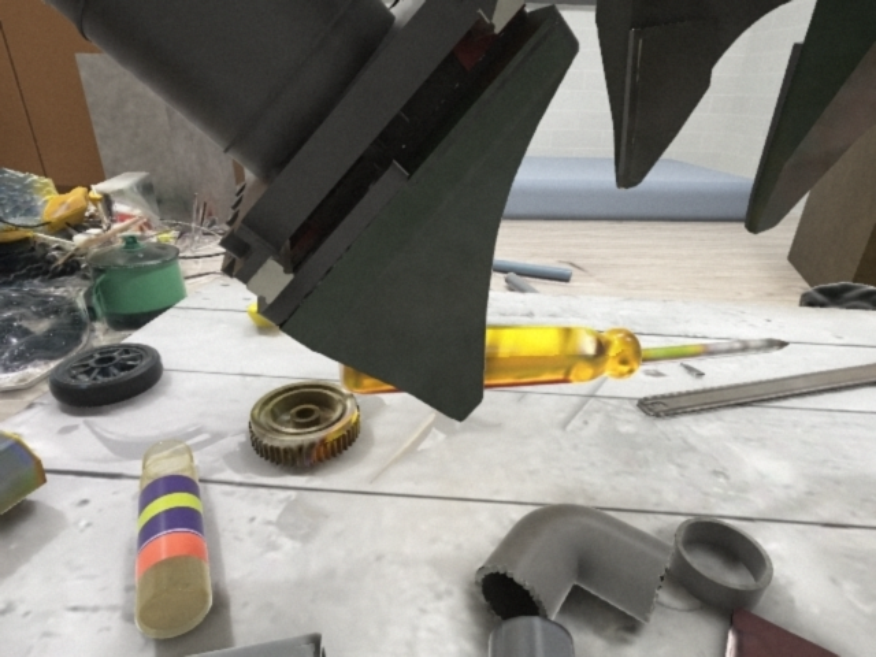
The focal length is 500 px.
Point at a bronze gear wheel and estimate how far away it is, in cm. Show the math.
Location: (331, 427)
Edges: (249, 423), (359, 423)
Apparent span = 359 - 249 = 110 px
Physical span ≈ 5.5 cm
Depth = focal length × physical span / apparent span = 500 × 5.5 / 110 = 25.0 cm
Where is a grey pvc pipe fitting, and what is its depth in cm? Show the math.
Location: (541, 565)
Edges: (483, 562), (669, 564)
Apparent span = √((669 - 483)² + (564 - 562)²) = 186 px
Physical span ≈ 6.2 cm
Depth = focal length × physical span / apparent span = 500 × 6.2 / 186 = 16.7 cm
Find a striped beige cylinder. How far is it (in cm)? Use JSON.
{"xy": [185, 581], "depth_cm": 16.3}
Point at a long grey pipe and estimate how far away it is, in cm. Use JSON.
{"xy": [538, 268], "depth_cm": 143.1}
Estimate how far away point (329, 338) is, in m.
0.128
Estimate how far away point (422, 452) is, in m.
0.258
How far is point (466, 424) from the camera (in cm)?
28.0
